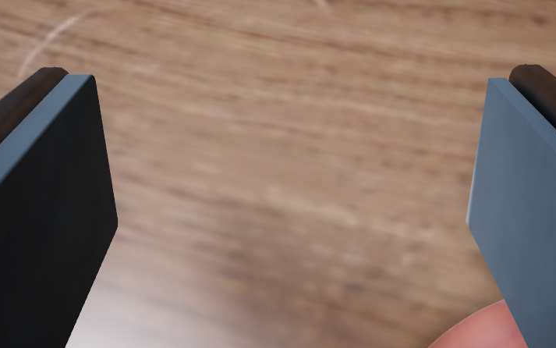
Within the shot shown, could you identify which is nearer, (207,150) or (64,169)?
(64,169)

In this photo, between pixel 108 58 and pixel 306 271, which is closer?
pixel 306 271

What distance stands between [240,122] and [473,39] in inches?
2.18

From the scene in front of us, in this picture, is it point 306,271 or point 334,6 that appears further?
point 334,6

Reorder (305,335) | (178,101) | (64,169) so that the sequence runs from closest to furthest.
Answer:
(64,169) → (305,335) → (178,101)

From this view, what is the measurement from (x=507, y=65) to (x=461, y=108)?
1.5 centimetres

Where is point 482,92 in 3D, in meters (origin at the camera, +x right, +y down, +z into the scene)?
(0.044, -0.018, 0.130)

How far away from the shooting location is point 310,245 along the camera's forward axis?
11.9 centimetres

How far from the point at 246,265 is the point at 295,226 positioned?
0.01 m

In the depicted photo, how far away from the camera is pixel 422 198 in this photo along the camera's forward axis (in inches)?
4.79

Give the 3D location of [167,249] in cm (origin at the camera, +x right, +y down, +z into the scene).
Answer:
(-2.2, 1.5, 12.0)

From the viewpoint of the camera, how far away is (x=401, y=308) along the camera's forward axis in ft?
0.37

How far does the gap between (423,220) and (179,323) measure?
51 mm

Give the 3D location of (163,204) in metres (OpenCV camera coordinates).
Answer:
(-0.023, 0.006, 0.124)

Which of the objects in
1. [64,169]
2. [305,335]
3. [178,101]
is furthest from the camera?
[178,101]

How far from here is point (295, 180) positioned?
0.409ft

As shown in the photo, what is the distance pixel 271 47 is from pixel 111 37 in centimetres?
3.7

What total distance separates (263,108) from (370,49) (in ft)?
0.09

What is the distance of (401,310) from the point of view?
11.4cm

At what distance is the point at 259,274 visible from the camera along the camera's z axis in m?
0.12

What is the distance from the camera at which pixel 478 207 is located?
75mm

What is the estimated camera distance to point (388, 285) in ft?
0.38

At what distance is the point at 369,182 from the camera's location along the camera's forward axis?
0.12 meters
